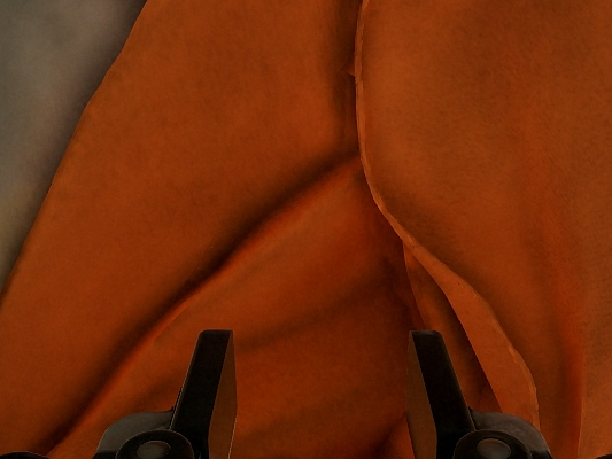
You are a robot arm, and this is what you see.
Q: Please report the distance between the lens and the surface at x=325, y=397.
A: About 0.250 m
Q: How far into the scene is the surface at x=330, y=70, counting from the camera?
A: About 0.233 m
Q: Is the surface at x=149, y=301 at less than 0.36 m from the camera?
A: Yes
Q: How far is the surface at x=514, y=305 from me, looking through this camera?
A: About 0.234 m
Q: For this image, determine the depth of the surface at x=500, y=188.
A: About 0.230 m
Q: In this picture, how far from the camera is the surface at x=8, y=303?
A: About 0.232 m
